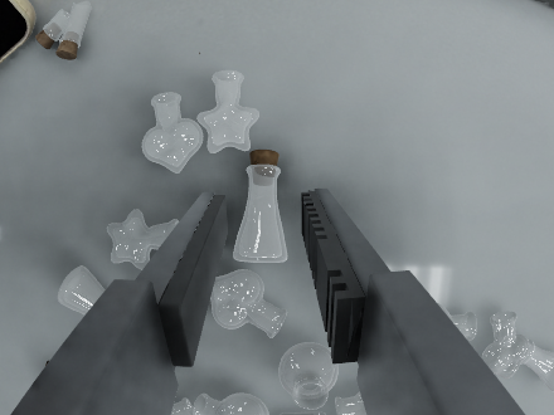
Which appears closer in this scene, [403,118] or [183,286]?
[183,286]

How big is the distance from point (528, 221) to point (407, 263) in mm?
51

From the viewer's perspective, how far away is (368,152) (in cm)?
10.8

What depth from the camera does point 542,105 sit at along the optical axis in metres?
0.10

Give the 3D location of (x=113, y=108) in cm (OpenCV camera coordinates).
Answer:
(-5.9, -3.5, 11.3)

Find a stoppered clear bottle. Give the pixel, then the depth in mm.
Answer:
[262, 195], 99 mm

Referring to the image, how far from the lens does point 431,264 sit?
10.6 centimetres

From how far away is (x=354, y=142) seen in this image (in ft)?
0.35

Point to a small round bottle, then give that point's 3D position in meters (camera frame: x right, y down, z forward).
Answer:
(319, 375), at (0.012, 0.047, 0.089)

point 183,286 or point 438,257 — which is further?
point 438,257

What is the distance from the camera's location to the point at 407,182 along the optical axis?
0.11 m

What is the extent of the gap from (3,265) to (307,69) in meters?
0.14

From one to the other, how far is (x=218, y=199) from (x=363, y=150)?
0.161 feet

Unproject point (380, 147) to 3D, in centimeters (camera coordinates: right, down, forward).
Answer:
(3.3, -1.9, 10.7)

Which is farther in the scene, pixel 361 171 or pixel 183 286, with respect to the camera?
pixel 361 171

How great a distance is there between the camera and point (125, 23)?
0.372 ft

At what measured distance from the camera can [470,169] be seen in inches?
4.15

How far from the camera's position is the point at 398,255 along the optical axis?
0.11 metres

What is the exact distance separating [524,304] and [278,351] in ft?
0.30
